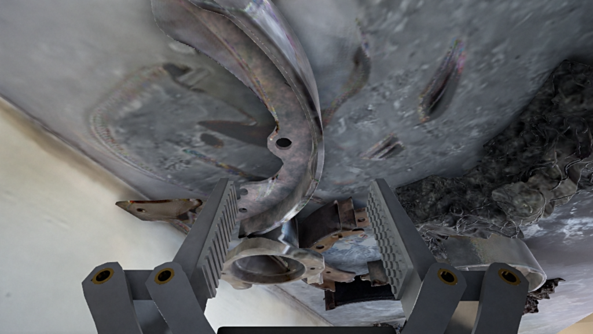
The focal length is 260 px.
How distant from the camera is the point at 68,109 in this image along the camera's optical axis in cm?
17.7

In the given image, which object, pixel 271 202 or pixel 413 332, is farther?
pixel 271 202

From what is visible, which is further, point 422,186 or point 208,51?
point 422,186

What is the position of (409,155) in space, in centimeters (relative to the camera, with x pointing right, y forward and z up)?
(9.4, 21.2, 1.0)

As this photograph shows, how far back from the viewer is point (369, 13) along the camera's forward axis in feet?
0.440

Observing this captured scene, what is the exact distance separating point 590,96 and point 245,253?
25.0 cm

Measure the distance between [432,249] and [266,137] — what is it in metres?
0.219

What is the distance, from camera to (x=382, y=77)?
16.1 centimetres

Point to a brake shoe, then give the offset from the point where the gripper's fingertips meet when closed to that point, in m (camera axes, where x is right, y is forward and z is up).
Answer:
(240, 31), offset (-0.029, -0.034, 0.074)

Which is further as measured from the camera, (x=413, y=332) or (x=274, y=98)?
(x=274, y=98)

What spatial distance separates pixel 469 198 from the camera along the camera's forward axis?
0.200m

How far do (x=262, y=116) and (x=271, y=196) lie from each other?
69mm

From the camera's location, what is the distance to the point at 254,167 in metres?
0.222

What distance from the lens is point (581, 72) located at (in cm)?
14.6

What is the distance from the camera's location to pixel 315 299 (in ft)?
1.696

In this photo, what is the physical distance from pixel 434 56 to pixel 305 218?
0.194 metres

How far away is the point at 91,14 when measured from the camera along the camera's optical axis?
13.3 cm

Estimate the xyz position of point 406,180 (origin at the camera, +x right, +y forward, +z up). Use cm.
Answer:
(10.2, 23.6, -1.2)
